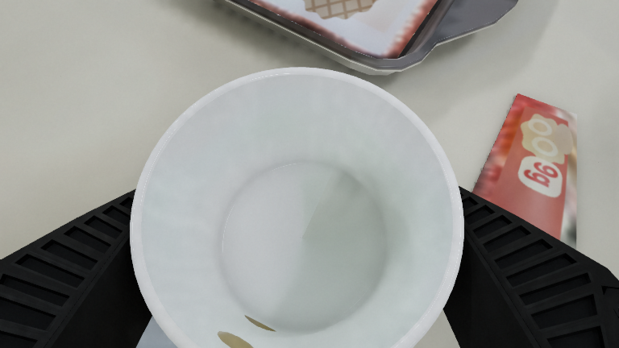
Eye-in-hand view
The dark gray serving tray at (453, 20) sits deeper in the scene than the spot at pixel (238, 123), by 6.2 cm.
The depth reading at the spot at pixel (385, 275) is 11.2 cm.
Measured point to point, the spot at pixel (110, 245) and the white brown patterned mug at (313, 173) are 8.1 cm apart.
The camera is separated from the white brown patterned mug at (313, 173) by 13.3 cm.
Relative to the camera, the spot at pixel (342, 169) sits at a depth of 13.3 cm.
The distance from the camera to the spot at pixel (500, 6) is 16.5 cm.
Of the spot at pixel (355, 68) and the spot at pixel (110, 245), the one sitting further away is the spot at pixel (355, 68).
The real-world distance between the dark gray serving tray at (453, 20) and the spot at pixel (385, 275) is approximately 13.8 cm.
